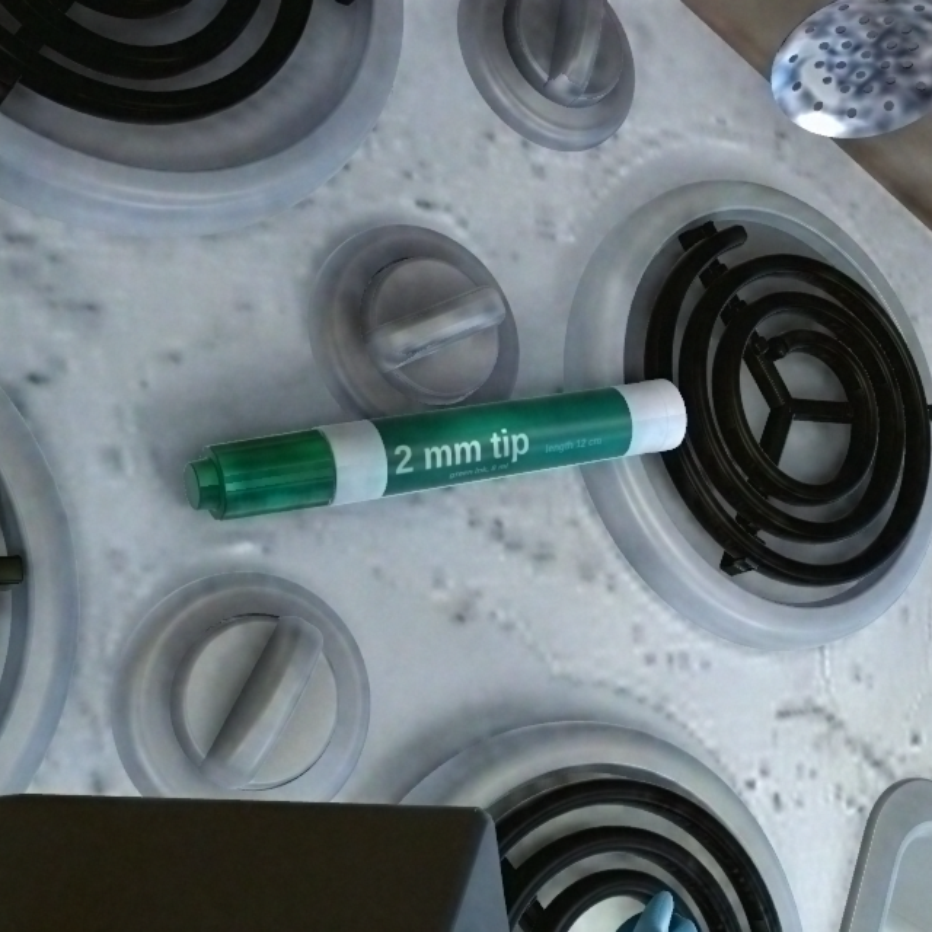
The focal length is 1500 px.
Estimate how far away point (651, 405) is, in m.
0.36
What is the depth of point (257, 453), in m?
0.30
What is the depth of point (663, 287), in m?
0.39
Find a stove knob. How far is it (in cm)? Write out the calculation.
Position in the image: (252, 724)
Endpoints: (254, 616), (254, 788)
Size in pixels = 788 - 616 = 172 px
Physical size ≈ 3.4 cm
Distance from the camera = focal length · physical size / size in pixels = 1500 · 3.4 / 172 = 29.7 cm
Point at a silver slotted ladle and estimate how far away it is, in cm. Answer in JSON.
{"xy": [910, 96], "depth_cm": 39.0}
